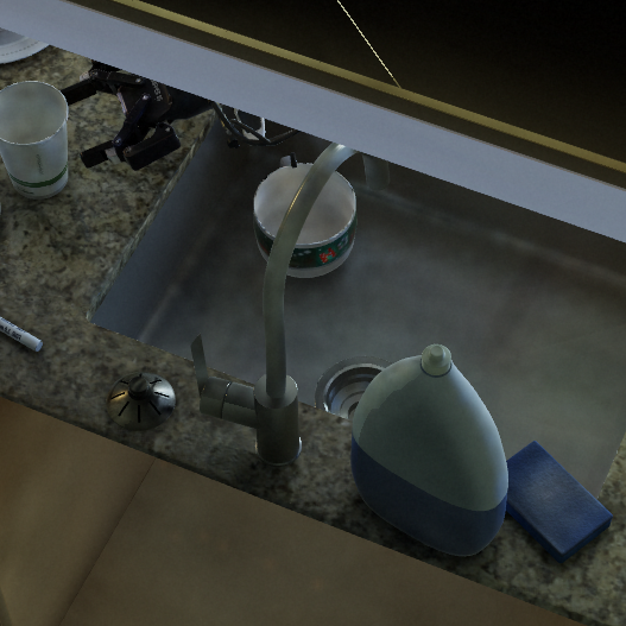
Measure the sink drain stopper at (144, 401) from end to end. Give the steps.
True size ≈ 7.1 cm
Opposite edges: (105, 401), (175, 401)
Size in pixels = 175 - 105 = 70 px
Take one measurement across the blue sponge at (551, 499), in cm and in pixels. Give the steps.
True size ≈ 7.1 cm
Opposite edges: (523, 527), (574, 477)
Size in pixels = √((574 - 523)² + (527 - 477)²) = 71 px
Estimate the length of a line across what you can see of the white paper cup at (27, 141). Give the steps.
True size ≈ 12.8 cm
Opposite edges: (27, 81), (27, 198)
Size in pixels = 198 - 81 = 117 px
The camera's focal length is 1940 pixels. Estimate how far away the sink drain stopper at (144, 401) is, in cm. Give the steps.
Depth = focal length × true size / size in pixels = 1940 × 7.1 / 70 = 196.8 cm
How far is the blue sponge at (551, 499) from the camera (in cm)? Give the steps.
Depth = focal length × true size / size in pixels = 1940 × 7.1 / 71 = 194.0 cm
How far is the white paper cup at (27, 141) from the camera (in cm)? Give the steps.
Depth = focal length × true size / size in pixels = 1940 × 12.8 / 117 = 212.2 cm
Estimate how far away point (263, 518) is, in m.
2.758
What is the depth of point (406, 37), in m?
1.298
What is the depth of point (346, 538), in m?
2.741
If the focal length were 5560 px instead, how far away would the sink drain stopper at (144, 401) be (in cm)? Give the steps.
Depth = focal length × true size / size in pixels = 5560 × 7.1 / 70 = 563.9 cm
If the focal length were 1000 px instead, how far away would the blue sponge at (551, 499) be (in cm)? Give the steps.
Depth = focal length × true size / size in pixels = 1000 × 7.1 / 71 = 100.0 cm
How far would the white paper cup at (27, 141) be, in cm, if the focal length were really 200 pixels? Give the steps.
Depth = focal length × true size / size in pixels = 200 × 12.8 / 117 = 21.9 cm
